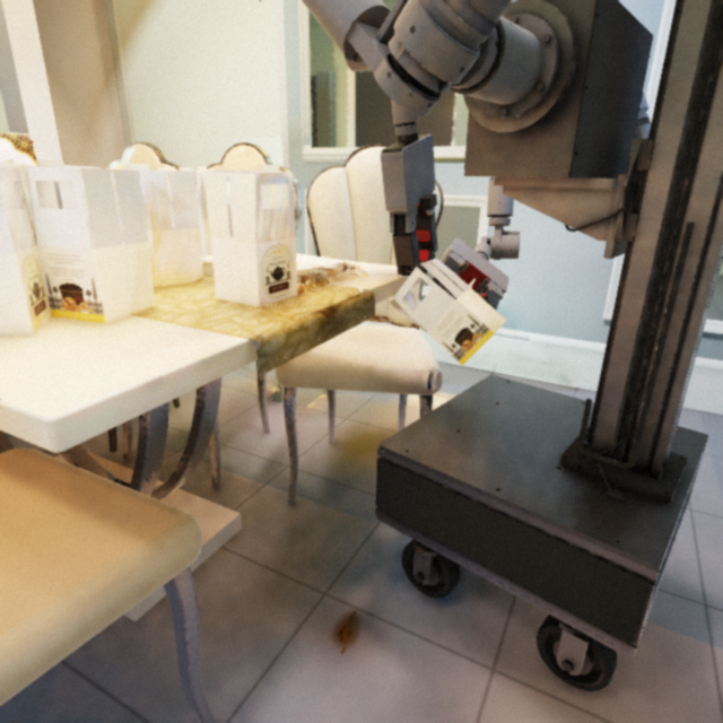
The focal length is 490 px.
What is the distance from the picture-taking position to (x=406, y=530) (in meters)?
1.023

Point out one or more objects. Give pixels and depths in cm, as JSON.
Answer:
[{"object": "white box", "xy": [452, 322], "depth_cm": 100.1}, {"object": "cream chair", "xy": [84, 538], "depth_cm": 64.8}, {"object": "gold leaf-patterned table runner", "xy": [319, 322], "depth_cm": 77.7}]

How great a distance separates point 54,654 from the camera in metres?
0.534

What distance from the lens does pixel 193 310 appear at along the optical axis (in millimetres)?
782

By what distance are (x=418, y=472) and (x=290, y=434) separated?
0.544 metres

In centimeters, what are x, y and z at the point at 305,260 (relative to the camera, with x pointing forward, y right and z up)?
(105.6, -12.0, 21.8)

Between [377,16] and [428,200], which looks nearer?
[377,16]

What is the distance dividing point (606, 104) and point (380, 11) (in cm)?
40.5

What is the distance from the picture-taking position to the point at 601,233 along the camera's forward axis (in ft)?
2.659

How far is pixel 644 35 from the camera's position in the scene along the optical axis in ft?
2.743

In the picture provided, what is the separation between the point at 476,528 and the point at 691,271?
555 millimetres

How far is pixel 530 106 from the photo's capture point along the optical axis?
69.7 cm

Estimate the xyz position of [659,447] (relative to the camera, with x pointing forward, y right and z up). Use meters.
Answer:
(0.863, 0.524, -0.152)

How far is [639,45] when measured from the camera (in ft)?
2.725

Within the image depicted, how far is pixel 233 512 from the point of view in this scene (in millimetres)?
1355

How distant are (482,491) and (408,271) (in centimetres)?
46.4

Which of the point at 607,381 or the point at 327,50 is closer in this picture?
the point at 607,381

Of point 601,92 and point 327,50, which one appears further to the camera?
point 327,50
